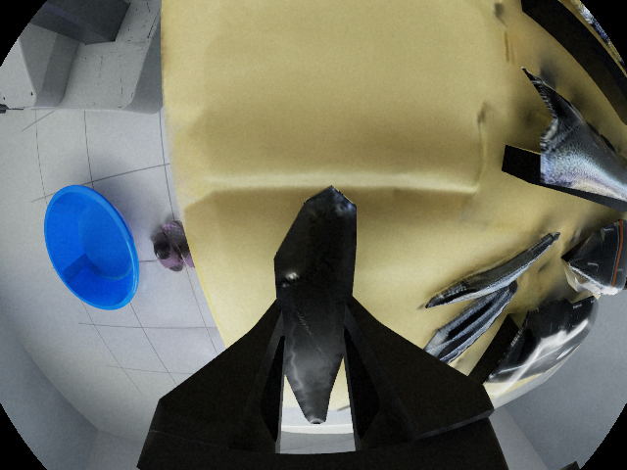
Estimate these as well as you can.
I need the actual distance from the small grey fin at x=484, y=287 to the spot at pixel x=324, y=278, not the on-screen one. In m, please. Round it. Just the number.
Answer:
0.10
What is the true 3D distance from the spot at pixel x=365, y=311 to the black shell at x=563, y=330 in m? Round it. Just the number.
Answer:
0.20
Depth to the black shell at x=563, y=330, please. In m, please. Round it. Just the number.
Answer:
0.11
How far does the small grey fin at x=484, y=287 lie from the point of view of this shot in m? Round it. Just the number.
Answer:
0.12
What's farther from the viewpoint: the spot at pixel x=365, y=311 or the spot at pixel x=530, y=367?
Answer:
spot at pixel x=530, y=367
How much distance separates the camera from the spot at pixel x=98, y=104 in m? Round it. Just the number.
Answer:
0.39
